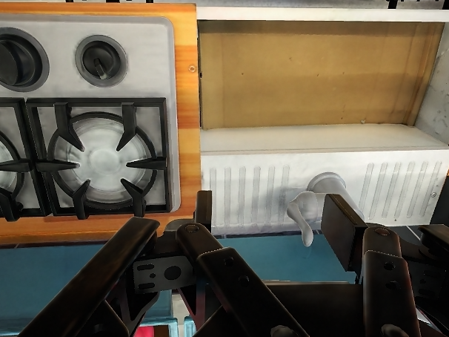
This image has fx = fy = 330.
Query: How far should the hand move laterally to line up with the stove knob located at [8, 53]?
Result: left 0.210 metres
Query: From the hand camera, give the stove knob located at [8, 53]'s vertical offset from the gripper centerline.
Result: up 0.077 metres
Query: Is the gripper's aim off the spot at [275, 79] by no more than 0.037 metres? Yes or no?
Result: no
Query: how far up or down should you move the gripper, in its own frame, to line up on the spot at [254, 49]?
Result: up 0.082 metres
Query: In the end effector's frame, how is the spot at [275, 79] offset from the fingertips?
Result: right 0.055 metres, then up 0.044 metres, then forward 0.301 metres
